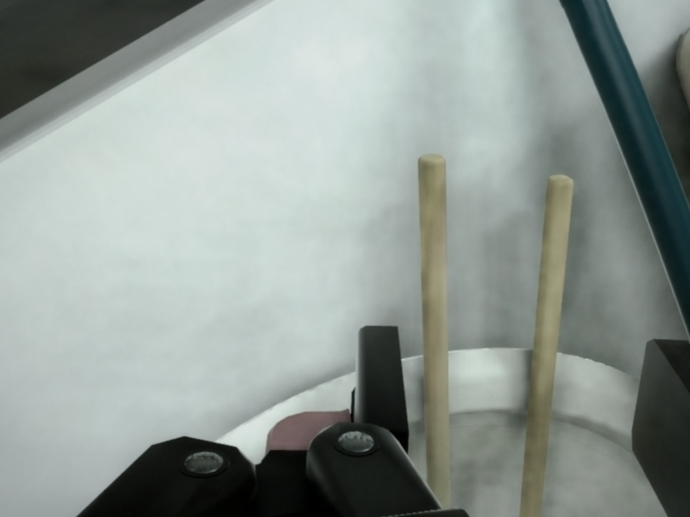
What is the distance between the camera and the wooden stirrer located at [437, 372] in centimeters? Use a full sentence. The camera's distance to the wooden stirrer located at [437, 372] comes out to 20.3 centimetres.
Please report the distance between the lens and point [366, 58]. Measure in centimeters. Use a full sentence. The camera's distance to point [366, 58] comes out to 21.2 centimetres.
What's the camera's distance to point [83, 355] in centimeters? Use a full sentence. The camera's distance to point [83, 355] comes out to 20.0 centimetres.
does point [91, 272] exceed 27 centimetres in distance from the camera no
Estimate the distance from the camera to point [102, 248]. Measure in centimeters. Use a full sentence. The distance from the camera to point [102, 248] is 19.7 centimetres.
Is point [687, 99] less than 11 centimetres from the camera? no
